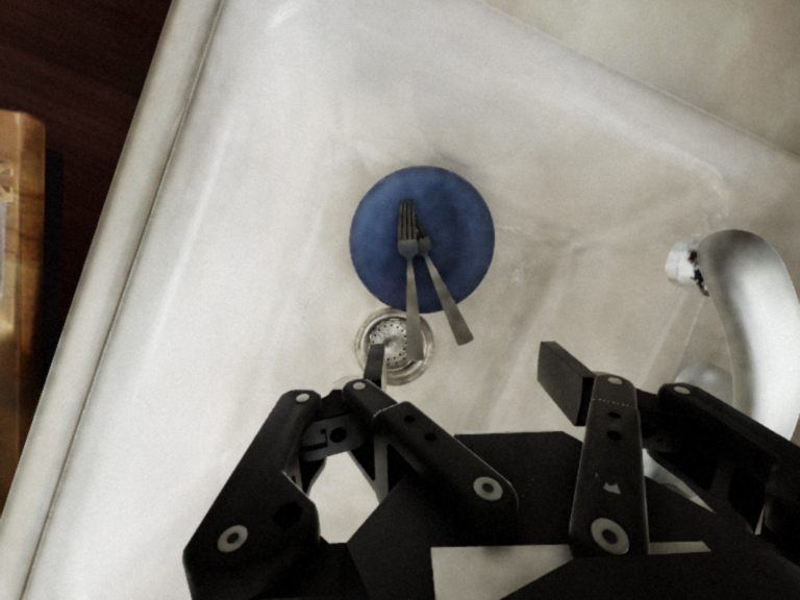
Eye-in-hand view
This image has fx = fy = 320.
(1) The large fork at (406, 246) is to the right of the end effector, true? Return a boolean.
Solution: false
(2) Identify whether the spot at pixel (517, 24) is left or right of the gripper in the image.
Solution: right
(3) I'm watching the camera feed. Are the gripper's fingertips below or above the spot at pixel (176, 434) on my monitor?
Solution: above
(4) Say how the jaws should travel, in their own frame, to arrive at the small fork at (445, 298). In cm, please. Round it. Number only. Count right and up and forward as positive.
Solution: (3, -3, 22)
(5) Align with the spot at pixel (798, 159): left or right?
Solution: right
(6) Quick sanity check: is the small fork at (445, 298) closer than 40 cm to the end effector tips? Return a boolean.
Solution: true
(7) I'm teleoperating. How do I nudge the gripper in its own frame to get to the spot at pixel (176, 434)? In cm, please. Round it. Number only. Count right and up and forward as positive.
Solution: (-25, -14, 12)
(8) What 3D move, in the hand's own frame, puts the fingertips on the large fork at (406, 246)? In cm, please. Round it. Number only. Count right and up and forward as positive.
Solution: (-2, 3, 27)
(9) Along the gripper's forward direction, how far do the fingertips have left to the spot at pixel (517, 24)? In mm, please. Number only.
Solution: 126
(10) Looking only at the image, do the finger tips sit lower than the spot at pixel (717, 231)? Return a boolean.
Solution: true
